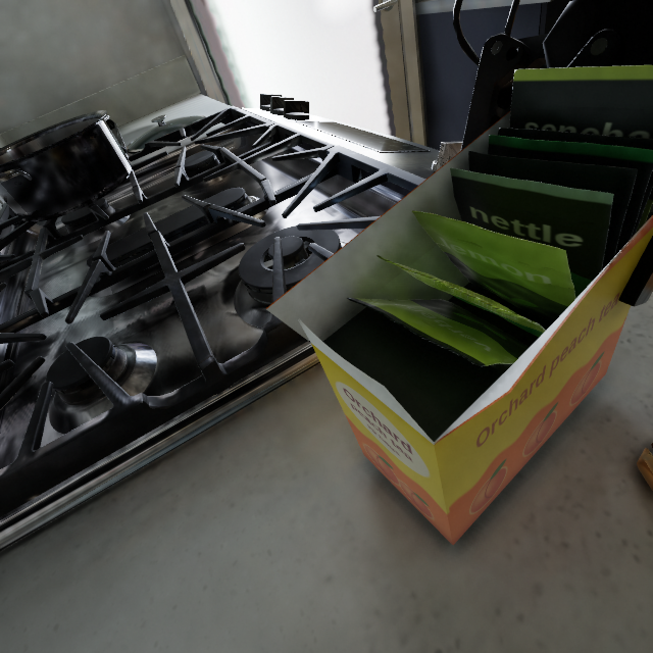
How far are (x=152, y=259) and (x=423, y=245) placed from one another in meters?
0.393

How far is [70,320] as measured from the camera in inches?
14.53

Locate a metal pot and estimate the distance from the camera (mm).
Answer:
(39, 189), 569 mm

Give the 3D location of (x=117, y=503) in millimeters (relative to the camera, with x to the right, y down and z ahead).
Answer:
(-142, 120, 262)

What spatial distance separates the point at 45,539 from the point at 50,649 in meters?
0.070

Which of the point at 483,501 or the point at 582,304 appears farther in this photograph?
the point at 483,501

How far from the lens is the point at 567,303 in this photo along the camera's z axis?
14.6cm

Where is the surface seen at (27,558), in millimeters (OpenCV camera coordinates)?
(-195, 151, 250)

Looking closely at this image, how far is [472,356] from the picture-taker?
0.122m

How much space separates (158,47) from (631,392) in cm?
161.8

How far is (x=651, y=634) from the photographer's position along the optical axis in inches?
6.06

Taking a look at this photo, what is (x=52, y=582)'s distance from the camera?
9.22 inches

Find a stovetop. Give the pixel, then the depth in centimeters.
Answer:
(29,472), 24.7 centimeters

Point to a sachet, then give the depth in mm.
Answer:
(433, 316), 155 mm

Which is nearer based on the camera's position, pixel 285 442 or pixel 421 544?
pixel 421 544

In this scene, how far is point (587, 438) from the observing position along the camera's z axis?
212 mm

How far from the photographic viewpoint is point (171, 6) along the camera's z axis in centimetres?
124.5

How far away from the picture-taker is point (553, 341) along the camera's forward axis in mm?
140

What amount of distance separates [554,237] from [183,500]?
0.255 m
